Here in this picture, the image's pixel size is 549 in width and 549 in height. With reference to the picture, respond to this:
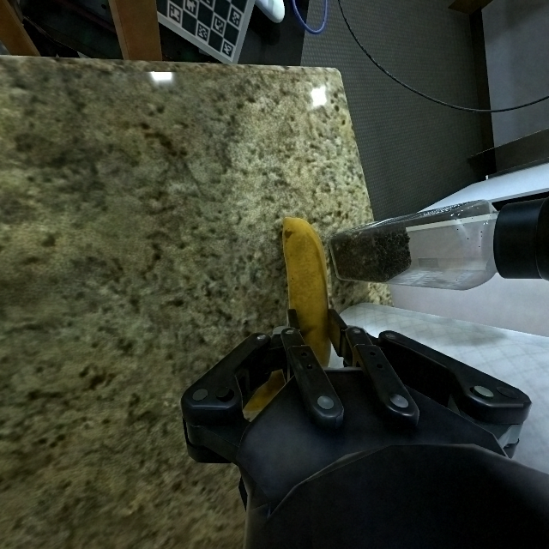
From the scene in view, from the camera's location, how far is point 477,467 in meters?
0.03

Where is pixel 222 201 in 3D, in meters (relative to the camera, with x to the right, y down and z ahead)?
(-0.045, -0.064, 0.174)

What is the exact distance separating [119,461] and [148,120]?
0.25 meters

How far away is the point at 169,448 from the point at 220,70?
1.044 ft

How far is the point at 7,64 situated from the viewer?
11.5cm

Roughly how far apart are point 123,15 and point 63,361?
0.963ft

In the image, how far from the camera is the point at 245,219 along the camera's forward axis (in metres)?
0.18

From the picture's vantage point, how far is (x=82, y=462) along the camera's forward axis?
138 millimetres

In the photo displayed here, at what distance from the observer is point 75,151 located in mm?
129

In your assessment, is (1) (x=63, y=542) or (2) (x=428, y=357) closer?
(2) (x=428, y=357)

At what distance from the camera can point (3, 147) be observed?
0.379ft

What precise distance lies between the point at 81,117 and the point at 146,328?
149mm

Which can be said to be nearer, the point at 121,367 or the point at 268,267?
the point at 121,367

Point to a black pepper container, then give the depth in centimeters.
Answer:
[366, 251], 18.8 centimeters

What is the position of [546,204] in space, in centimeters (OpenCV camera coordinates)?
(14.2, -3.7, 10.4)

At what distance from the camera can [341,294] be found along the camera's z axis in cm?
24.4

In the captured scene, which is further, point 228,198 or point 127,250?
point 228,198

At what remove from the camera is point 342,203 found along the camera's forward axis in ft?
0.78
